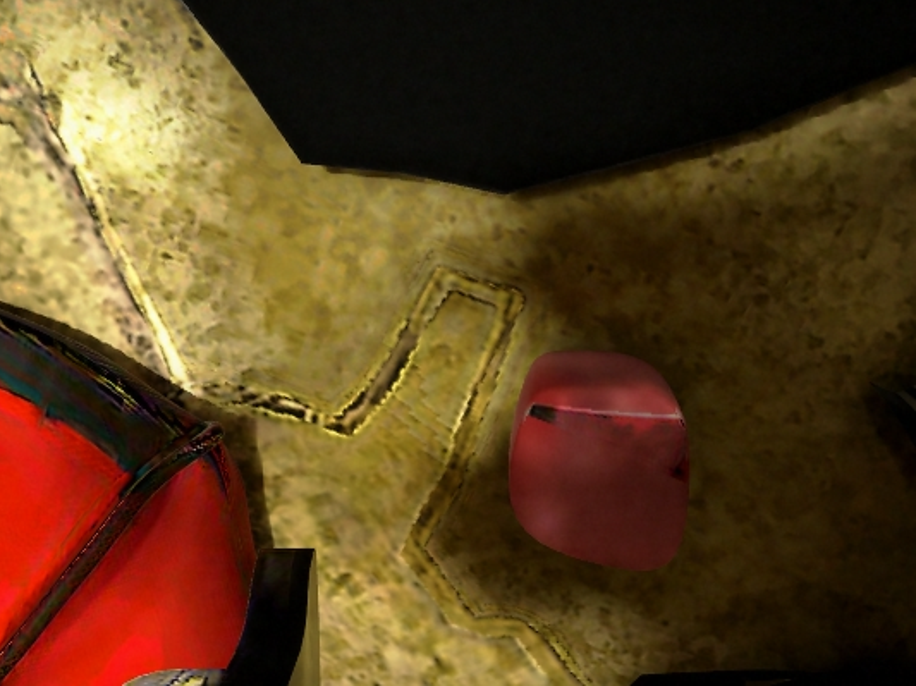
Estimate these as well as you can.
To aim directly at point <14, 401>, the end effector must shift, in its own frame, down.
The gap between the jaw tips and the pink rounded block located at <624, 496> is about 13 centimetres.
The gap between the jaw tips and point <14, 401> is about 21 centimetres.
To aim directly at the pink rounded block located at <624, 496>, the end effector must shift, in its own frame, down.
